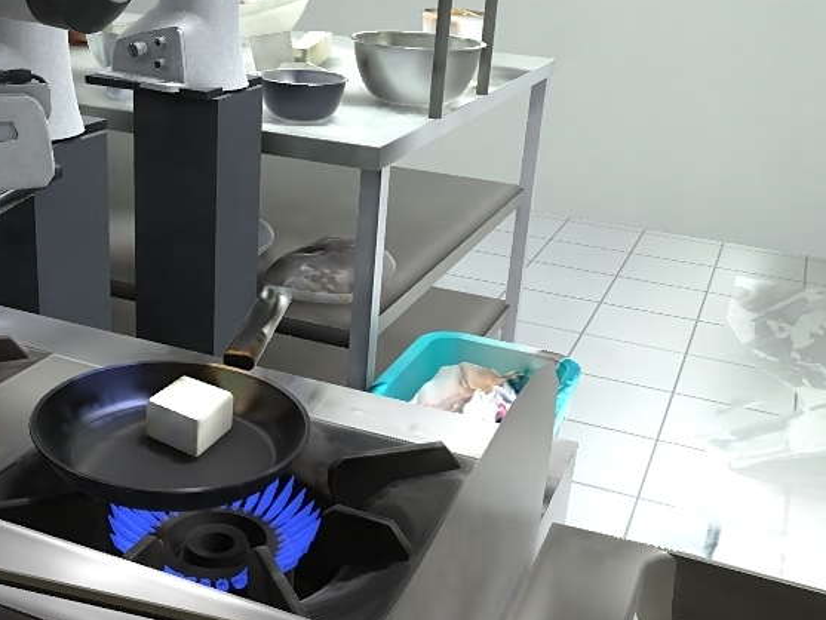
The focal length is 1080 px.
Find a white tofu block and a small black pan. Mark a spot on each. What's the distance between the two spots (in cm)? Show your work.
White tofu block: at (175, 416), depth: about 76.6 cm
Small black pan: at (134, 470), depth: about 74.4 cm
Offset in the image plane: about 4.4 cm
Depth offset = 76.6 - 74.4 = 2.2 cm
Straight-line distance = sqrt(offset in the image plane^2 + depth offset^2) = sqrt(4.4^2 + 2.2^2) = 4.9 cm
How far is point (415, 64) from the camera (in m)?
1.893
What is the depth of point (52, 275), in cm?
123.5
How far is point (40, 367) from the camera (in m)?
0.943
